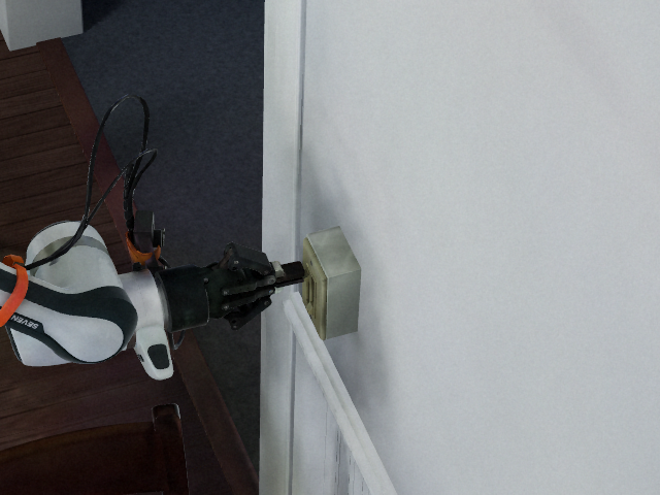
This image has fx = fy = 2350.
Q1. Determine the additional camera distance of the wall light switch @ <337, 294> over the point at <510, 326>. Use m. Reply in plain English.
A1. 0.48m farther.

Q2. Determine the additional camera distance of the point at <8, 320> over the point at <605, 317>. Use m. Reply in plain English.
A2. 0.49m farther.

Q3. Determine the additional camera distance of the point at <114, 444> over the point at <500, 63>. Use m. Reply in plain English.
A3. 0.73m farther.

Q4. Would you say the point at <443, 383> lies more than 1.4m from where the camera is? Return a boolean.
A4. True

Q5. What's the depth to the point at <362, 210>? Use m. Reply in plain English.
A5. Estimated at 2.71m.

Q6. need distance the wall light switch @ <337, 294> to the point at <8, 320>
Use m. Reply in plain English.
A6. ~0.43m

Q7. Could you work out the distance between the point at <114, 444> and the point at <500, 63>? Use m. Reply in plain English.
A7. I get 0.94m.

